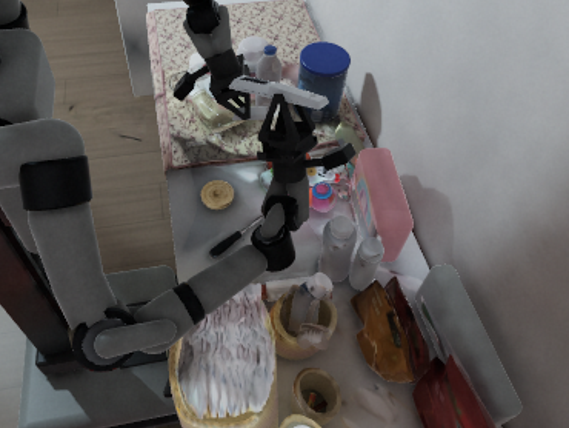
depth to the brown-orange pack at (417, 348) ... 35.5 inches
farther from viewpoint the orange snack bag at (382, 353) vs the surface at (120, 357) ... the orange snack bag at (382, 353)
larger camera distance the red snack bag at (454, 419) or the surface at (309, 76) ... the surface at (309, 76)
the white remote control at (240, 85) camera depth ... 31.1 inches
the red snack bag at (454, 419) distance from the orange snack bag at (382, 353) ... 5.9 inches
